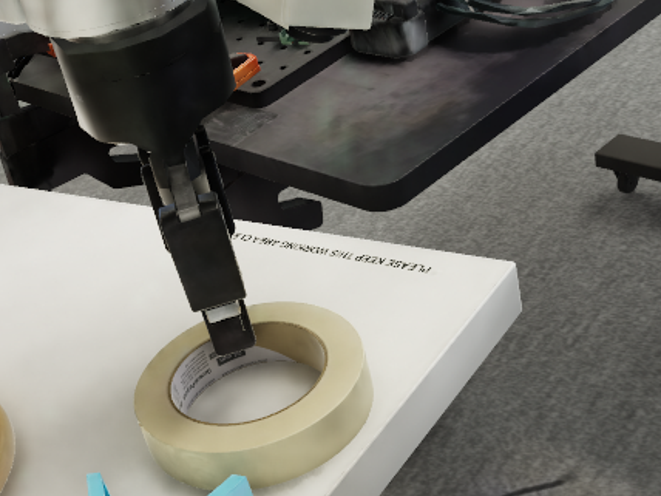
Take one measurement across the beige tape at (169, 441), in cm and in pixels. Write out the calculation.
Physical size ≈ 11.2 cm
Edges: (143, 436), (367, 359)
Apparent size = √((367 - 143)² + (436 - 359)²) = 237 px
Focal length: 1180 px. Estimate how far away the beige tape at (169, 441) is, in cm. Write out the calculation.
Depth = focal length · physical size / apparent size = 1180 · 11.2 / 237 = 55.8 cm
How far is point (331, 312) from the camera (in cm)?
60.0
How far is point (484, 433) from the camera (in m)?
1.622
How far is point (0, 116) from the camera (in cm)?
100.3
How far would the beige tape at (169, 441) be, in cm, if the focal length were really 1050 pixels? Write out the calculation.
Depth = focal length · physical size / apparent size = 1050 · 11.2 / 237 = 49.6 cm
